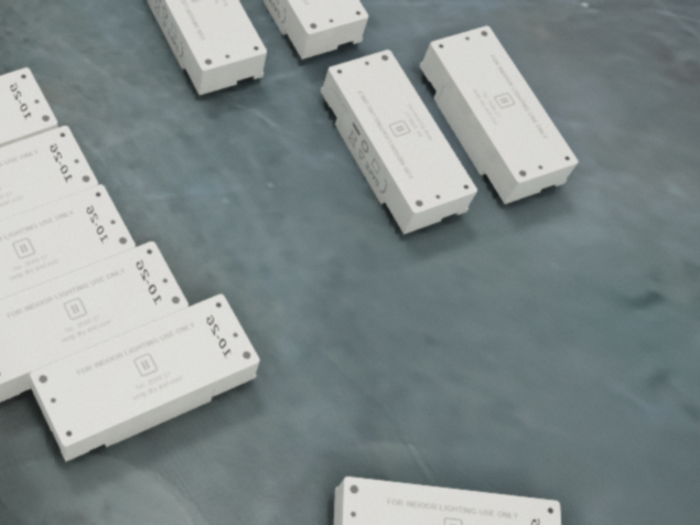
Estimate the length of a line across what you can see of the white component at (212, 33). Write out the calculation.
True size ≈ 4.4 cm
Endpoints: (174, 54), (247, 16)
Size in pixels = sqrt((247 - 174)^2 + (54 - 16)^2) = 82 px
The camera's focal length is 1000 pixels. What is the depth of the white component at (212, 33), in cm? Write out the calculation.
Distance = focal length * true size / size in pixels = 1000 * 4.4 / 82 = 53.7 cm
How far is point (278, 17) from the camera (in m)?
0.550
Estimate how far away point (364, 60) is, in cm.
52.0
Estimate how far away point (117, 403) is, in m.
0.428
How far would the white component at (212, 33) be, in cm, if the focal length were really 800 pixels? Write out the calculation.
Distance = focal length * true size / size in pixels = 800 * 4.4 / 82 = 42.9 cm
